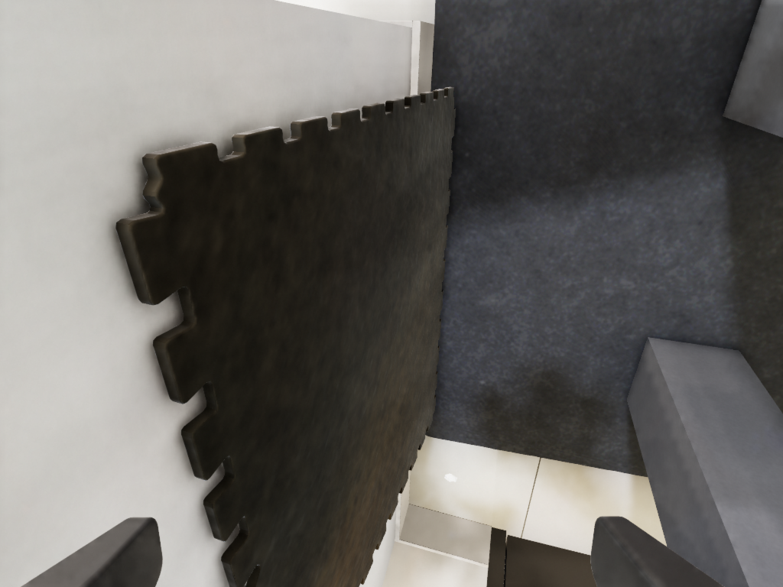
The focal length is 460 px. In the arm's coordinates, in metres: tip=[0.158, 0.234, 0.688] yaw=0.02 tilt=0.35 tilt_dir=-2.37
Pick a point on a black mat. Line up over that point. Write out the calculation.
Black mat: pixel (327, 348)
Going straight down, the gripper lands at: (513, 103)
Gap right in the picture ~ -0.120 m
Gap up in the picture ~ -0.151 m
Picture right, in the arm's axes = (cos(yaw), sin(yaw)) = (cos(0.02), sin(0.02)) = (1.000, 0.020)
Picture up, in the arm's axes = (-sin(yaw), cos(yaw)) = (-0.020, 1.000)
Move = gap right * picture right + gap up * picture up = -0.120 * (1.000, 0.020) + (-0.151) * (-0.020, 1.000) = (-0.117, -0.153) m
Goal = tip + move = (0.158, 0.234) + (-0.117, -0.153) = (0.041, 0.081) m
Distance to move = sqrt((-0.117)**2 + (-0.153)**2) = 0.193 m
Lined up before the move (within 0.02 m)? 0.193 >= 0.02, so no
